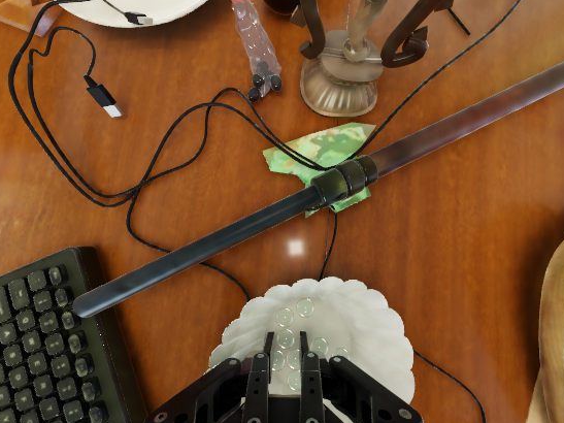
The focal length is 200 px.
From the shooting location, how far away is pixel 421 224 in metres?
0.198

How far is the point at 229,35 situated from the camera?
0.757 feet

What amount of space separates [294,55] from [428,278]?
28.1cm

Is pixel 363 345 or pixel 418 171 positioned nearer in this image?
pixel 363 345

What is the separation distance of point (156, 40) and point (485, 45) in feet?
1.238

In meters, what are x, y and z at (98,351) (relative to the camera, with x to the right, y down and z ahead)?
(-0.157, 0.121, 0.177)

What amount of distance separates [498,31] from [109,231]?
0.486 meters

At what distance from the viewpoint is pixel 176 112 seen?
22.3 centimetres

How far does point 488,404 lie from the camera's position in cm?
17.7

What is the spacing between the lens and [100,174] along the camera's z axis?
218 mm

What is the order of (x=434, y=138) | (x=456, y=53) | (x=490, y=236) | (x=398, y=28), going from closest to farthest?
1. (x=398, y=28)
2. (x=434, y=138)
3. (x=490, y=236)
4. (x=456, y=53)

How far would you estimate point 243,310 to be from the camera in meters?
0.144

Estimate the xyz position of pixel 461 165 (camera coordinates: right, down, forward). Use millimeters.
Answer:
(195, -49, 203)

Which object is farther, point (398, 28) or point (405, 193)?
point (405, 193)

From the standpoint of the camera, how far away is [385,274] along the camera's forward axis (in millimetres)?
194

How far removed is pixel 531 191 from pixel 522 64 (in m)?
0.147

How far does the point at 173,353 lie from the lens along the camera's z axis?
0.640ft
